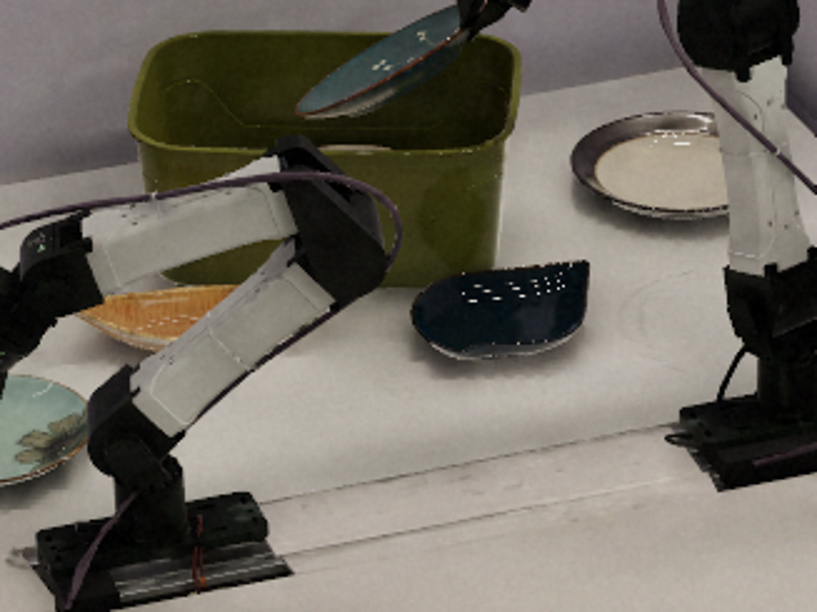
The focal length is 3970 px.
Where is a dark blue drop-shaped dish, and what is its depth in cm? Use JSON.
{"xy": [468, 298], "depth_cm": 389.8}
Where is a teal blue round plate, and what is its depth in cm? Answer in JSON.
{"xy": [413, 61], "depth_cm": 395.4}
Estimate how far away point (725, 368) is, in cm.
377.9
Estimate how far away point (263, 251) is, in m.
3.922
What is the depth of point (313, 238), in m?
3.337
